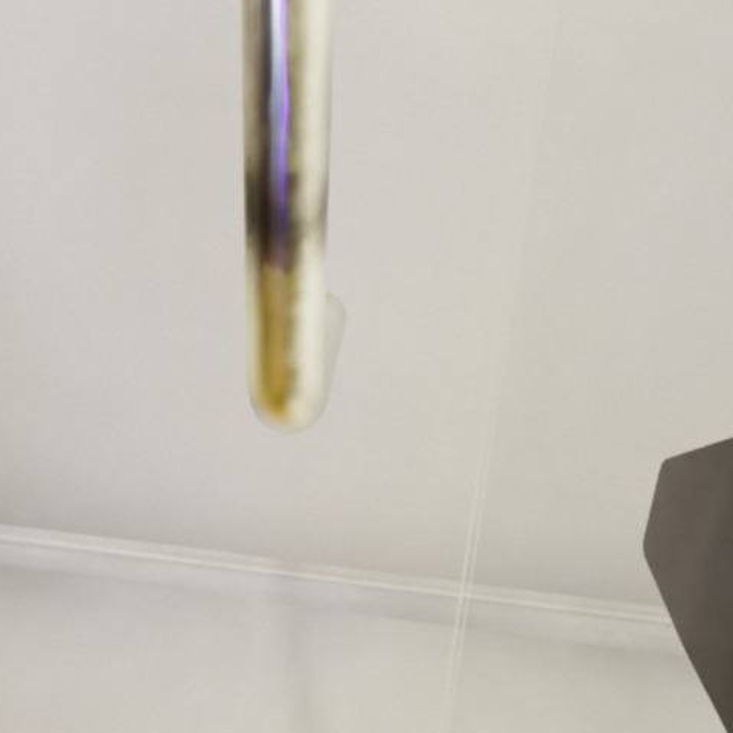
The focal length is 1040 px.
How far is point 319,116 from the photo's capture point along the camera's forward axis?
216 millimetres

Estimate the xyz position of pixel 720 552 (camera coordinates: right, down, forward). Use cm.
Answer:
(3.0, 1.6, 9.0)

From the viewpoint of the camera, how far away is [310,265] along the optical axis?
233 mm

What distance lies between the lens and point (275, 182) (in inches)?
8.69

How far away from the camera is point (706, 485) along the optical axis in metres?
0.093

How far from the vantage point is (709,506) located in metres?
0.092

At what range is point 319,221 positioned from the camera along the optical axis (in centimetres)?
23.0

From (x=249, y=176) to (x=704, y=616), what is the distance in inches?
6.12

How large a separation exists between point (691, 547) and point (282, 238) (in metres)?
0.147

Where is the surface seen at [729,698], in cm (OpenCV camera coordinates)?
(3.0, 2.8, 8.9)

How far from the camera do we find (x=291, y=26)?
0.204 metres

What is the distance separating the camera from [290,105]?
0.212 metres

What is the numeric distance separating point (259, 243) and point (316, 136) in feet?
0.089

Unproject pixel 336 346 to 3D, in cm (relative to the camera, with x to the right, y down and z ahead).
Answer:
(-0.9, -0.6, 29.3)

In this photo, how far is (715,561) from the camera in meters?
0.091

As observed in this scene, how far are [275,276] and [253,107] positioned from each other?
38 millimetres

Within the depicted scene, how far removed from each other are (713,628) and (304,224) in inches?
6.00
